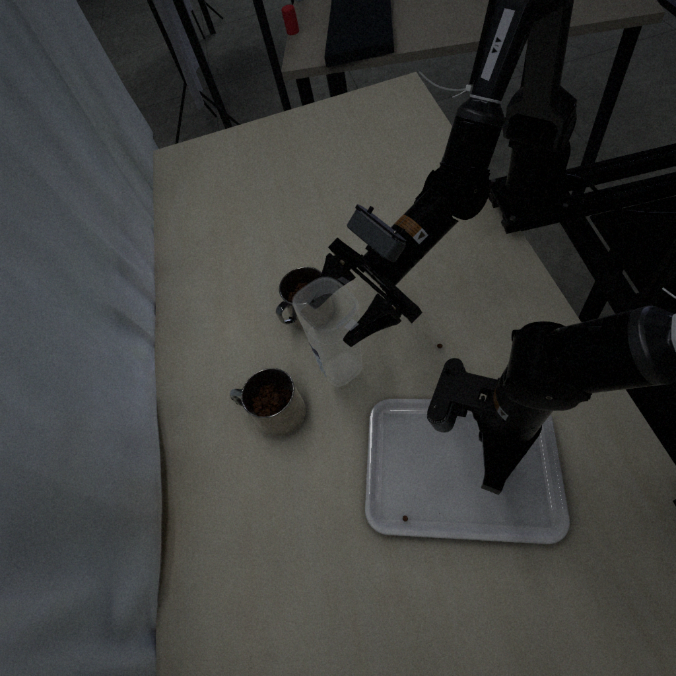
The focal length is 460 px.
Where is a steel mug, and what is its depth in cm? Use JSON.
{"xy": [277, 424], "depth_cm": 68.6}
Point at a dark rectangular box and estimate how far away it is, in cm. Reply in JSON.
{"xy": [353, 39], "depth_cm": 128.4}
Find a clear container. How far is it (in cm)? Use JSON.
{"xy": [325, 319], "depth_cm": 56.4}
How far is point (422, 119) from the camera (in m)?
1.092
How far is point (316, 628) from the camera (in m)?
0.580
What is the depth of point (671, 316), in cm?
31.7
